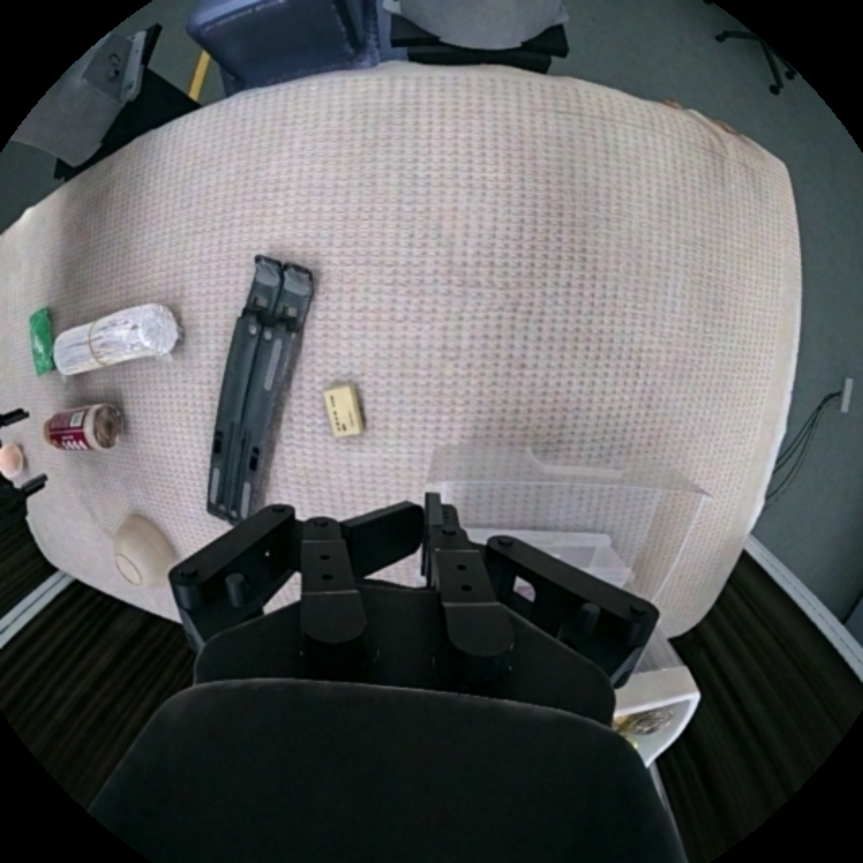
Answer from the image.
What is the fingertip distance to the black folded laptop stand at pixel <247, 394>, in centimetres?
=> Roughly 22.3 centimetres
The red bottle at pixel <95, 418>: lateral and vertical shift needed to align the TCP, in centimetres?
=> Left: 37.0 centimetres, up: 3.1 centimetres
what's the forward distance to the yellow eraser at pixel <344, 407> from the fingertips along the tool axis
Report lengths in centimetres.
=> Roughly 14.6 centimetres
